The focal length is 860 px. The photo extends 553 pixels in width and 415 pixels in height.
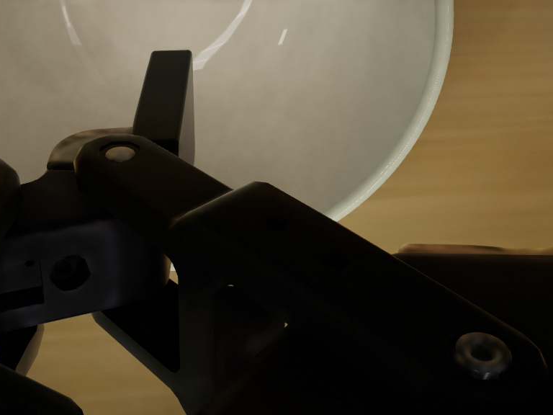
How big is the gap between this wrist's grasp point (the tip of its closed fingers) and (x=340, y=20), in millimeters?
86

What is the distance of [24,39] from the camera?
239 millimetres

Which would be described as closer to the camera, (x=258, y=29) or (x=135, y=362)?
(x=258, y=29)

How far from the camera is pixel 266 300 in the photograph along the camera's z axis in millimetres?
88

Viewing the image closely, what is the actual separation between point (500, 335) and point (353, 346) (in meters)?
0.013

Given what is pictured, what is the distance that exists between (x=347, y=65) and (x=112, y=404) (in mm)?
196

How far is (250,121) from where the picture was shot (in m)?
0.268

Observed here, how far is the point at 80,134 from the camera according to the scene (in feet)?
0.423

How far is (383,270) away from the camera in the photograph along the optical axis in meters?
0.086

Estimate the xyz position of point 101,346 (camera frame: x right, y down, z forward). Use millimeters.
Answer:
(-71, 57, 347)

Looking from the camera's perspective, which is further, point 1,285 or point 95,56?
point 95,56

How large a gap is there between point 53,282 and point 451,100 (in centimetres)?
21.7

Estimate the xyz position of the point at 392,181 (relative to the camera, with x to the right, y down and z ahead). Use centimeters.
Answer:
(4.3, -1.0, 32.2)

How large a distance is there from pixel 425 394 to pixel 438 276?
23 millimetres

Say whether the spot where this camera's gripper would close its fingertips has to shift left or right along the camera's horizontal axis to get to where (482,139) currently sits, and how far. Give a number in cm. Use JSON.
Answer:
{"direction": "right", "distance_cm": 4.9}

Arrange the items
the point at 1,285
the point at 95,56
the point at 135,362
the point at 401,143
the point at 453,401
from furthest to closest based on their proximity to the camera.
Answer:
the point at 135,362, the point at 95,56, the point at 401,143, the point at 1,285, the point at 453,401

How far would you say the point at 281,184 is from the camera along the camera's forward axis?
0.842 ft

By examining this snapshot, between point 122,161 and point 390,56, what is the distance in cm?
14.1

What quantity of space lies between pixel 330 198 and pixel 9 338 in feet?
0.466

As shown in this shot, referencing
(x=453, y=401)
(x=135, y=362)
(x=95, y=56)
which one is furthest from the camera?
(x=135, y=362)

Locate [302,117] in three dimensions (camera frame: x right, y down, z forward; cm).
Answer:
(0.8, -2.7, 26.2)

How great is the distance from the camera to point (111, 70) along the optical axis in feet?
0.851

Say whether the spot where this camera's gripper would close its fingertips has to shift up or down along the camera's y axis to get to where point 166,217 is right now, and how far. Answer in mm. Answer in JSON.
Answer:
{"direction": "down", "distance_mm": 28}

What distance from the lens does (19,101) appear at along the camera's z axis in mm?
237

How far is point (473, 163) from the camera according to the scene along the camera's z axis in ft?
1.065

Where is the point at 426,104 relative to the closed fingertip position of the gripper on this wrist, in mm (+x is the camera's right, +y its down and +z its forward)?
(12, 0, 55)

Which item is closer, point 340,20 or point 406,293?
point 406,293
